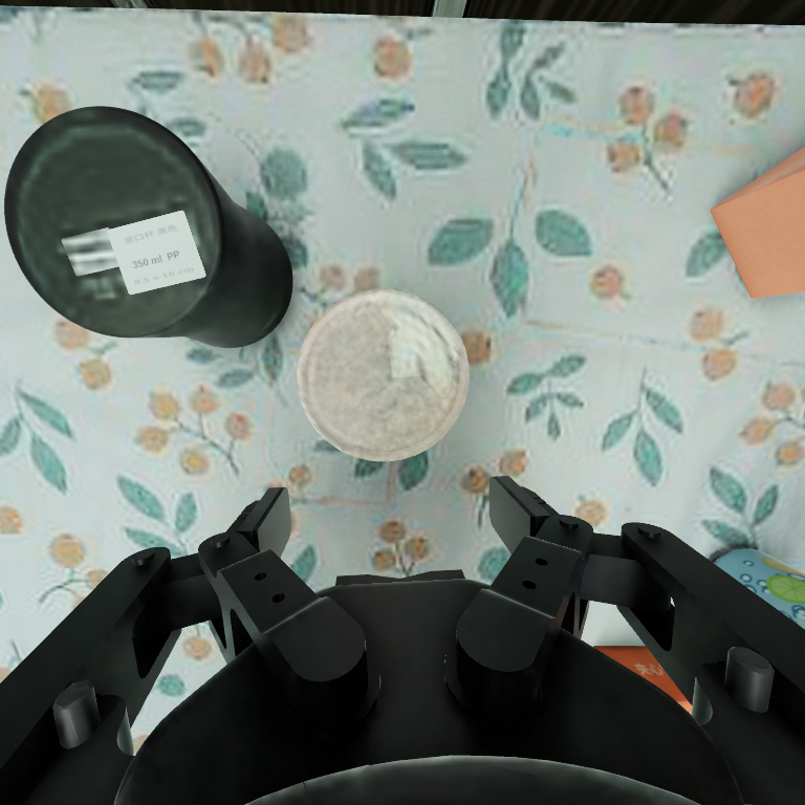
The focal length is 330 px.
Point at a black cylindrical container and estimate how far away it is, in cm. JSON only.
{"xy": [135, 188], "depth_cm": 12.4}
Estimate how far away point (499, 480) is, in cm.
13.3
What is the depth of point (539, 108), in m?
0.206
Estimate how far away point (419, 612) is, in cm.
6.9
